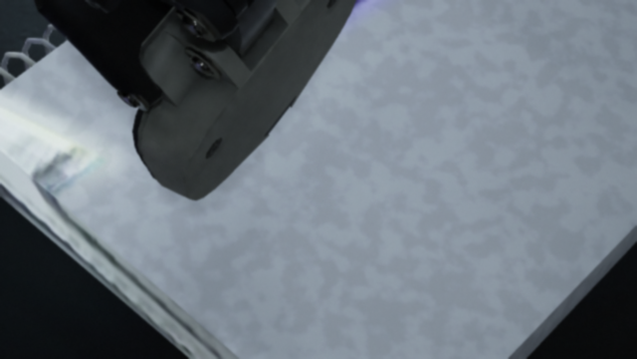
**Question:** What distance is point <551, 58> from the camera at?
[A] 17.2 inches
[B] 8.4 inches
**Answer:** [A]

**Question:** i need the depth for point <594, 78>
[A] 32.8 inches
[B] 17.1 inches
**Answer:** [B]

**Question:** If you stretched a string from point <493, 123> straight to point <530, 144>, how long would it be?
**Answer:** 0.5 inches

**Question:** If I'm looking through this camera, how far away is point <554, 132>?
[A] 34.4 inches
[B] 16.7 inches
**Answer:** [B]

**Question:** Let me check the distance from point <594, 78> to point <174, 277>.
[A] 5.5 inches
[B] 27.5 inches
[C] 9.4 inches
[D] 16.0 inches
**Answer:** [A]

**Question:** How far does the camera sit from point <483, 42>?
[A] 34.6 inches
[B] 24.4 inches
[C] 17.2 inches
**Answer:** [C]

**Question:** Can you tell how far point <530, 144> is from the camera?
[A] 3.9 inches
[B] 1.9 inches
[C] 16.5 inches
[D] 8.0 inches
**Answer:** [C]

**Question:** Find the distance between point <551, 58> and point <554, 132>.
[A] 1.6 inches
[B] 2.6 inches
[C] 1.0 inches
**Answer:** [C]

